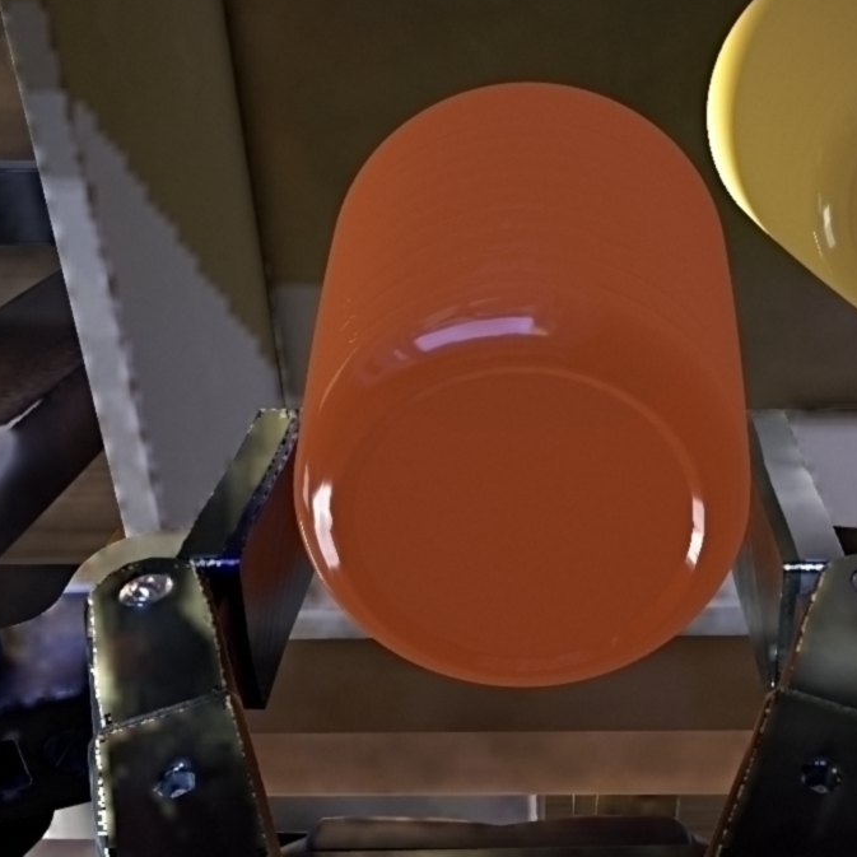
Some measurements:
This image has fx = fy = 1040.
### How wide is the orange cup at pixel (x=487, y=312) from the gripper's point of view? Tell me briefly.
Approximately 54 mm.

### How much distance separates the camera from the orange cup at pixel (x=487, y=312)? Answer in a sentence.
Its depth is about 117 mm.

